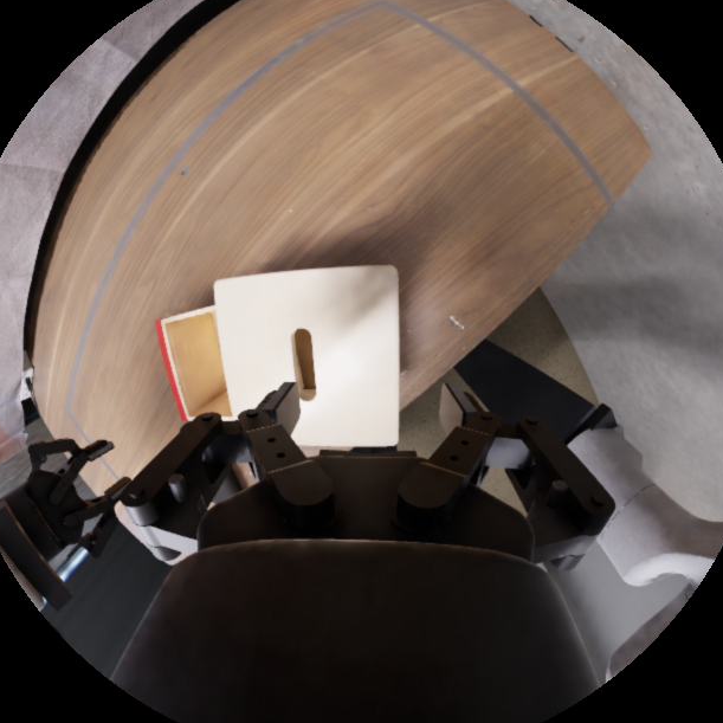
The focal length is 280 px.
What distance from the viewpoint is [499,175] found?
0.26 metres

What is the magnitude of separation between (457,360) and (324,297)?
7.56 inches

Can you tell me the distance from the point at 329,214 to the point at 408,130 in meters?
0.15

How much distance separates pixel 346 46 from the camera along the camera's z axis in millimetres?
212

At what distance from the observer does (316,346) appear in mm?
215

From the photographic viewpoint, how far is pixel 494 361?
696 mm

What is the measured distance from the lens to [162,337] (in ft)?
0.79

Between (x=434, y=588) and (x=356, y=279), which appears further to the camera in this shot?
(x=356, y=279)

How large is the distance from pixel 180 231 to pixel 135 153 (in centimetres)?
20.3

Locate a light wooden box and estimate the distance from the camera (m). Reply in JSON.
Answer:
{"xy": [357, 380], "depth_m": 0.221}

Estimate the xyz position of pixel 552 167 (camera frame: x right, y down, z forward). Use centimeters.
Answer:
(25.0, -25.1, 24.7)

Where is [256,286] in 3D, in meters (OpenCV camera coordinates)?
(-0.082, -0.058, 0.205)

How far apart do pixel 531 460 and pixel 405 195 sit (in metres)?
0.29

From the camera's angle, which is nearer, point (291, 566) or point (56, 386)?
point (291, 566)

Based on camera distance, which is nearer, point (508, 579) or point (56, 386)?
point (508, 579)

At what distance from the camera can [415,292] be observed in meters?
0.31

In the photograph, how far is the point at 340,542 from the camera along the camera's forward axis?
2.6 cm

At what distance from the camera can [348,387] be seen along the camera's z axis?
0.22m
